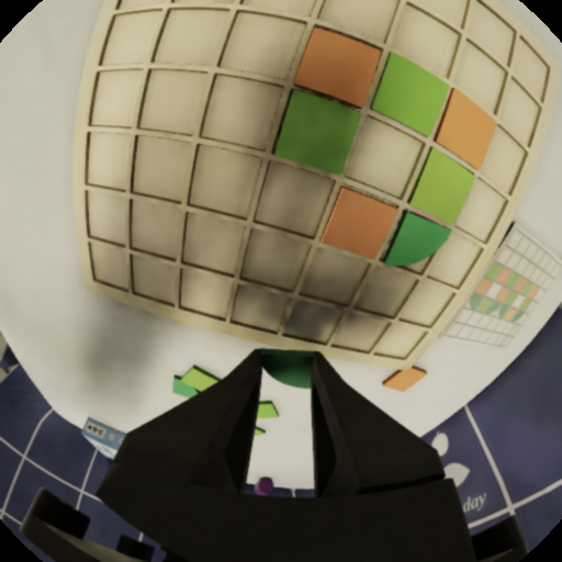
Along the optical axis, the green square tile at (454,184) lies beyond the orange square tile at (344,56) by 2 centimeters.
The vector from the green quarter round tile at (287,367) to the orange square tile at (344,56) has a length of 13 centimeters.
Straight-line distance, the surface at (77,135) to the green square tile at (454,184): 17 centimeters.
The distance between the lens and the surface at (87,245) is 11 centimeters.
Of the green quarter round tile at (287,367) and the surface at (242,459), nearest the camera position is the surface at (242,459).
